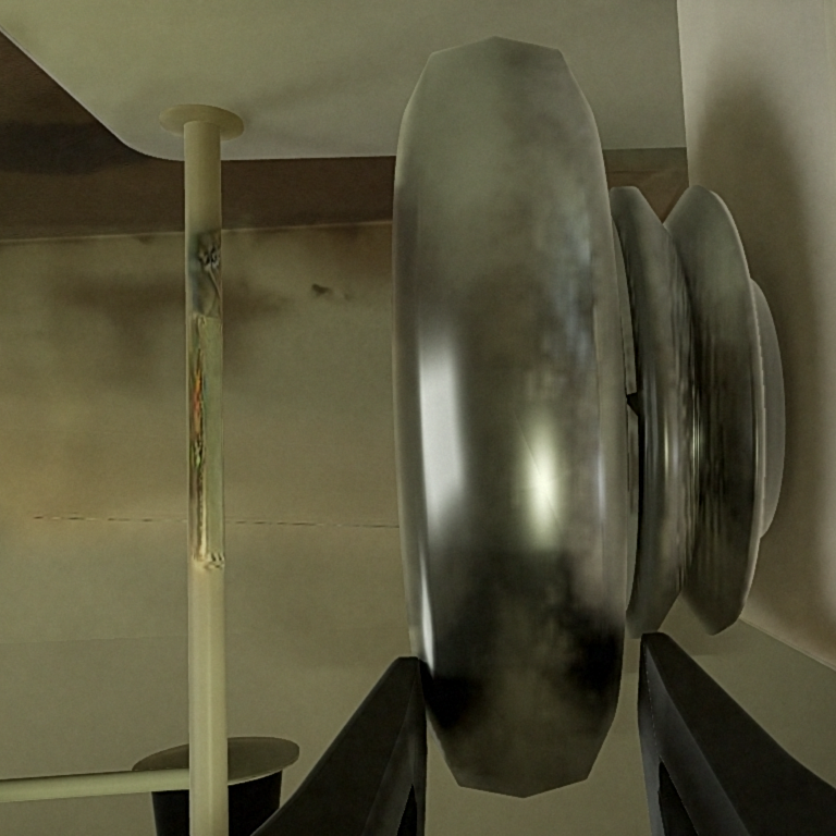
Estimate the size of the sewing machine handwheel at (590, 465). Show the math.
True size: about 8.3 cm
Opposite edges: (577, 82), (601, 747)
Size in pixels = sqrt((601 - 577)^2 + (747 - 82)^2) = 665 px
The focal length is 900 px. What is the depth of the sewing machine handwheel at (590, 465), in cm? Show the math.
Distance from the camera = focal length * true size / size in pixels = 900 * 8.3 / 665 = 11.2 cm
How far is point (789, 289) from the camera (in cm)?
13.0
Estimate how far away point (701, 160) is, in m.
0.183
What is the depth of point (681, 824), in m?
0.097
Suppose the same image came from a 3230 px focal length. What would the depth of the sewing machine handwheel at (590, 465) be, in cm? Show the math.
Distance from the camera = focal length * true size / size in pixels = 3230 * 8.3 / 665 = 40.3 cm
